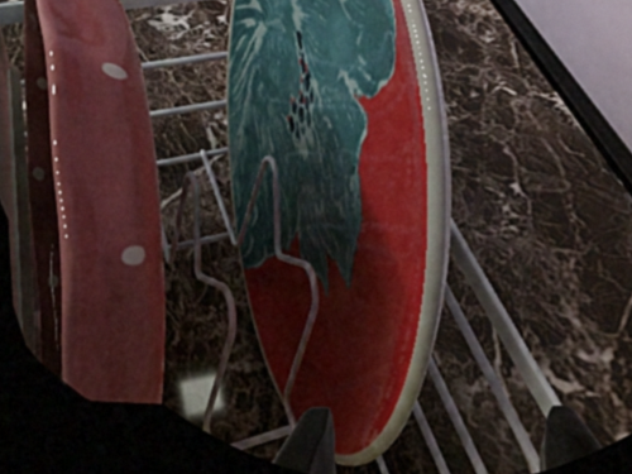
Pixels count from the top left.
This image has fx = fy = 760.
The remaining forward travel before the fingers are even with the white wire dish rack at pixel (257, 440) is 130 millimetres.
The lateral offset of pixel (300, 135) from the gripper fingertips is 55 millimetres to the left.
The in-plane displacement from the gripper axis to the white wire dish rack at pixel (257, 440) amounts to 67 millimetres to the left and 155 millimetres down.
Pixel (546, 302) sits 294 millimetres from the gripper's fingertips.
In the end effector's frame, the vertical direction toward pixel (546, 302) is down.
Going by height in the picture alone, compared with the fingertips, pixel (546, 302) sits higher.
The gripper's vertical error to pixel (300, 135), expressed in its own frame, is 64 millimetres down.
